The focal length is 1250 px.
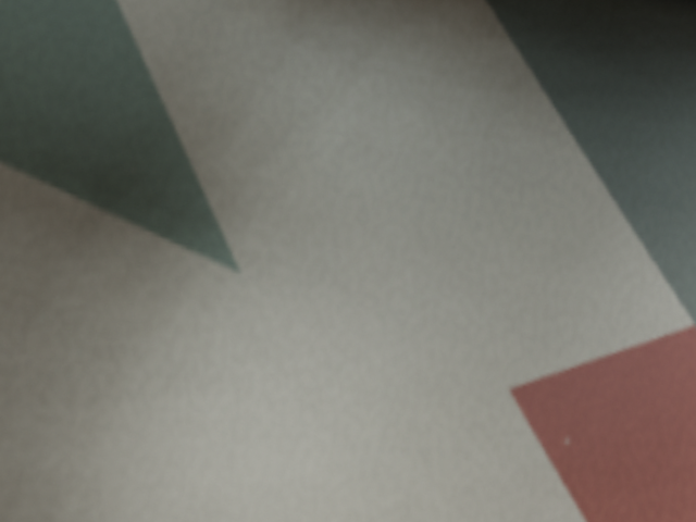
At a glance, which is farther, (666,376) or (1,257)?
(666,376)

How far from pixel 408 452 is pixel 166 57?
0.278ft

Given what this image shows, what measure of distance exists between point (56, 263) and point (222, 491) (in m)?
0.05

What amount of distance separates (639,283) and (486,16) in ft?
0.20

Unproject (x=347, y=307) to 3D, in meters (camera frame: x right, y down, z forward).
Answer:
(0.000, 0.009, 0.232)

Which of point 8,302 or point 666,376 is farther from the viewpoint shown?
point 666,376

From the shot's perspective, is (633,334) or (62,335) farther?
(633,334)

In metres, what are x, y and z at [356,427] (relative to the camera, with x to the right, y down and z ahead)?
(0.001, 0.031, 0.229)

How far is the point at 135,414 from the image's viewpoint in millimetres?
222

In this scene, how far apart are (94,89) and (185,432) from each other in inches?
2.49

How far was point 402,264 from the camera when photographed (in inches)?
9.23

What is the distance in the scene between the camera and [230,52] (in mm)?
231

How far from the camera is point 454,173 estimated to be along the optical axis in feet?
0.78

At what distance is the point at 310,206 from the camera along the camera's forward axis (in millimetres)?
232

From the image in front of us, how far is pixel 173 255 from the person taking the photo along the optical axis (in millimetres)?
226

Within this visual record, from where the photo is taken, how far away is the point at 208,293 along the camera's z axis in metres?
0.23

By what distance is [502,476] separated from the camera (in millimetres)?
234

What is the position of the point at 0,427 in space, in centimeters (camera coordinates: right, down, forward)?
(-6.0, 2.9, 21.7)

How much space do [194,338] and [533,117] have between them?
0.08m

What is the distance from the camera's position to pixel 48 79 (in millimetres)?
225

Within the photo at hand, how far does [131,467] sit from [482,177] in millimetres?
85
